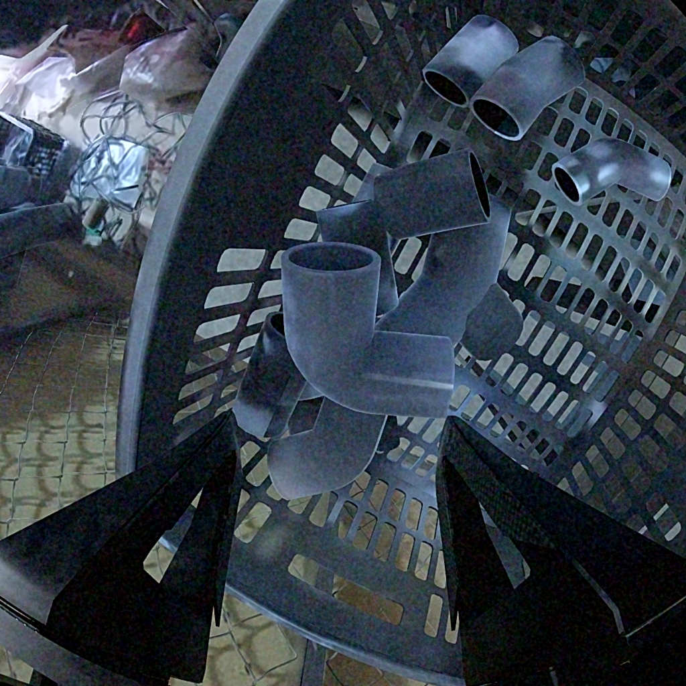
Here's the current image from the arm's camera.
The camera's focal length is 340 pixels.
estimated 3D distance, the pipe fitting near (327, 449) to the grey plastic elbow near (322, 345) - 83 mm
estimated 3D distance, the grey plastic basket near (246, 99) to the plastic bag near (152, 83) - 959 mm
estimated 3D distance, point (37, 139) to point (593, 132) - 1283 mm
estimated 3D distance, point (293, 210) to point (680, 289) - 303 mm
